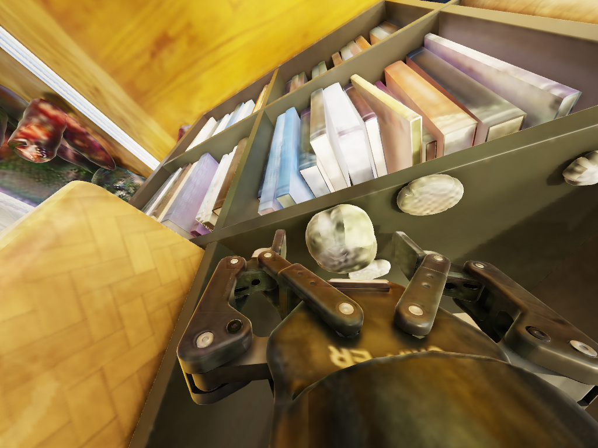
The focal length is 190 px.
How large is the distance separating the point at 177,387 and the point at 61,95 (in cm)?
124.6

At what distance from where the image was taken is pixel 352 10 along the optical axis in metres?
0.573

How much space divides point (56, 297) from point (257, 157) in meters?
0.287

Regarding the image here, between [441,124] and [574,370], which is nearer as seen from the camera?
[574,370]

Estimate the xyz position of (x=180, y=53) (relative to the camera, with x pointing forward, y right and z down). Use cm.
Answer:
(66.3, -40.4, -58.2)

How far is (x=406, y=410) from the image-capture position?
3.1 centimetres

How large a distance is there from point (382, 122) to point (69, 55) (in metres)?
1.092

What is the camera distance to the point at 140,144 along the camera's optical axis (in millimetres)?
930

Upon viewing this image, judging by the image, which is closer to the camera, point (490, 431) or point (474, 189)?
point (490, 431)

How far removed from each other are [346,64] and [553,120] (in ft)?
1.142

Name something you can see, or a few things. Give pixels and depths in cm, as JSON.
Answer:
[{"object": "rounded stone ornament", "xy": [341, 245], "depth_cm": 14.4}, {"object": "cream oval stone", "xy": [446, 188], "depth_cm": 12.8}]

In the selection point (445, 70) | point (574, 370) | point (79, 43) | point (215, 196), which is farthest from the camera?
point (79, 43)

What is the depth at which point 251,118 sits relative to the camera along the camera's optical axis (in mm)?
447

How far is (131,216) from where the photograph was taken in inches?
6.48

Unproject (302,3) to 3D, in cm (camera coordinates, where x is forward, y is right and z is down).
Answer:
(56.6, 1.1, -64.5)

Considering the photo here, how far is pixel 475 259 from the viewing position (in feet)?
0.728

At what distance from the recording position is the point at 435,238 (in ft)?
0.637

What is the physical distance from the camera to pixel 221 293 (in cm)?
8.5
